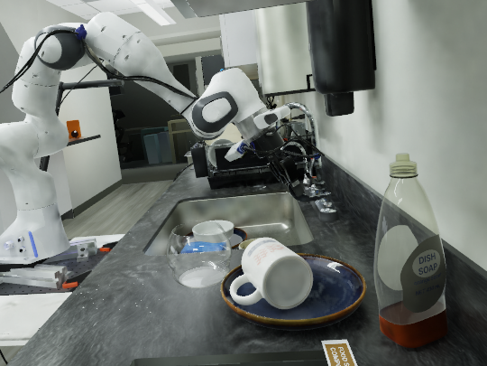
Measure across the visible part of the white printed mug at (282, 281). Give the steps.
Actual size ≈ 11.5 cm
Edges: (241, 265), (310, 292)
Apparent size = √((310 − 241)² + (292 − 265)²) = 74 px
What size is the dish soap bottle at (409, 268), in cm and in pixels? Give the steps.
Actual size ≈ 20.5 cm
Edges: (407, 177), (412, 347)
Apparent size = √((412 − 407)² + (347 − 177)²) = 170 px
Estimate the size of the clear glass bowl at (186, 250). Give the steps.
Actual size ≈ 11.8 cm
Edges: (165, 254), (231, 254)
Apparent size = 231 − 165 = 66 px
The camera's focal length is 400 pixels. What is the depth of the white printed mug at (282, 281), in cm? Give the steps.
Distance = focal length × actual size ÷ apparent size = 400 × 11.5 ÷ 74 = 62.2 cm
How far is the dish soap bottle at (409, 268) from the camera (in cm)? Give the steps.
Distance = focal length × actual size ÷ apparent size = 400 × 20.5 ÷ 170 = 48.2 cm
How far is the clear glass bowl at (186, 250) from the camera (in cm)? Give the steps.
Distance = focal length × actual size ÷ apparent size = 400 × 11.8 ÷ 66 = 71.5 cm
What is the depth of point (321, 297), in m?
0.61
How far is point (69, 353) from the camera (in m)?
0.56
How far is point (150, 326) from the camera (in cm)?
60.5
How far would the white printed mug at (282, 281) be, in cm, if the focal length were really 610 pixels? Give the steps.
Distance = focal length × actual size ÷ apparent size = 610 × 11.5 ÷ 74 = 94.8 cm
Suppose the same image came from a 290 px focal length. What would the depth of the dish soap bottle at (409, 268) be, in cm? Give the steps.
Distance = focal length × actual size ÷ apparent size = 290 × 20.5 ÷ 170 = 35.0 cm
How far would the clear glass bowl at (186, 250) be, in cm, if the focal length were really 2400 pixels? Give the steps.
Distance = focal length × actual size ÷ apparent size = 2400 × 11.8 ÷ 66 = 429.1 cm
